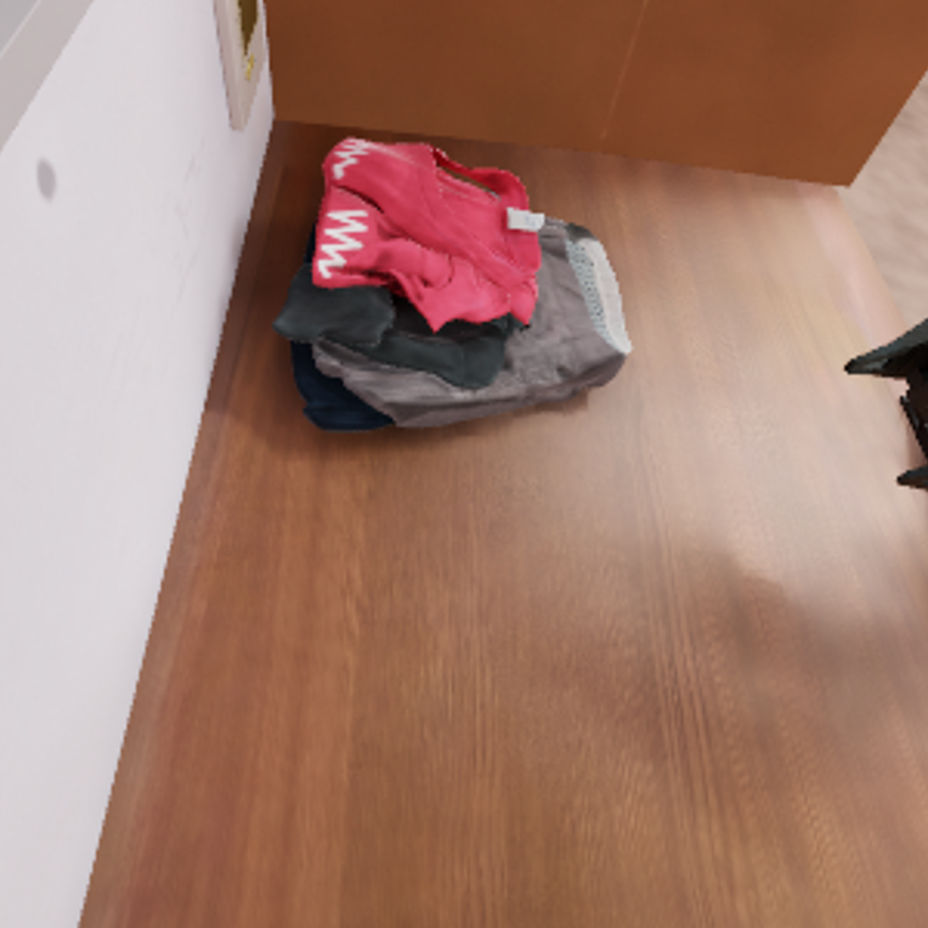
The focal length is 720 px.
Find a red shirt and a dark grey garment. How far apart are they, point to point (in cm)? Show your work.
Red shirt: pixel (378, 239), depth ≈ 65.3 cm
Dark grey garment: pixel (474, 351), depth ≈ 64.5 cm
Gap across the image ≈ 13.5 cm
Depth gap = 65.3 - 64.5 = 0.8 cm
Straight-line distance = sqrt(gap across the image^2 + depth gap^2) = sqrt(13.5^2 + 0.8^2) = 13.5 cm
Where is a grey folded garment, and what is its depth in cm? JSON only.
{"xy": [576, 307], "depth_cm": 74.9}
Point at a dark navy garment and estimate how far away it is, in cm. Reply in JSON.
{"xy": [329, 400], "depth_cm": 62.4}
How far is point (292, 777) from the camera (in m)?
0.481
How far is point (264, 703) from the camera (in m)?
0.505
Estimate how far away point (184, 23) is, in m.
0.516
